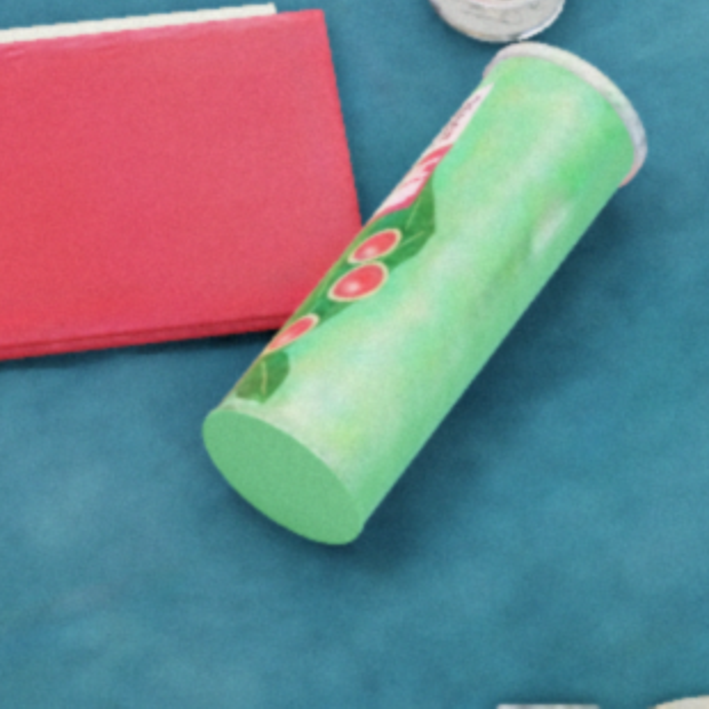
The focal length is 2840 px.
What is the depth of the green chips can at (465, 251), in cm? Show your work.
Actual size: about 20.4 cm
Endpoints: (256, 507), (597, 91)
Size in the image = sqrt((597 - 256)^2 + (507 - 91)^2) = 538 px
Depth = focal length * actual size / size in the image = 2840 * 20.4 / 538 = 107.7 cm
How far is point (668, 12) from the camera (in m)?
1.19
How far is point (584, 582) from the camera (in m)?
1.03
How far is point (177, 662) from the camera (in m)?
1.01
